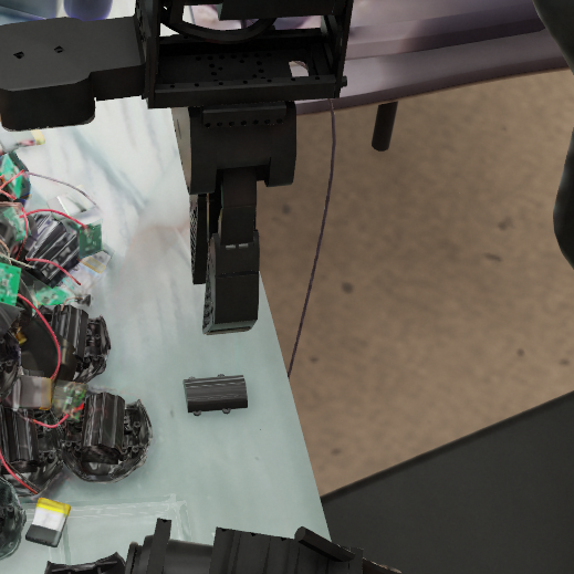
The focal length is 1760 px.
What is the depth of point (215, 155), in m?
0.886
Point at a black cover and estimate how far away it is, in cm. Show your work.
Pixel: (220, 394)
Endpoints: (185, 397), (246, 392)
Span in the image = sqrt((246 - 185)^2 + (397 - 392)^2) = 61 px
Physical span: about 3.8 cm
Distance = focal length * physical span / span in the image = 1760 * 3.8 / 61 = 109.6 cm
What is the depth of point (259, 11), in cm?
82.9
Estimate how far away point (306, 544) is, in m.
0.689
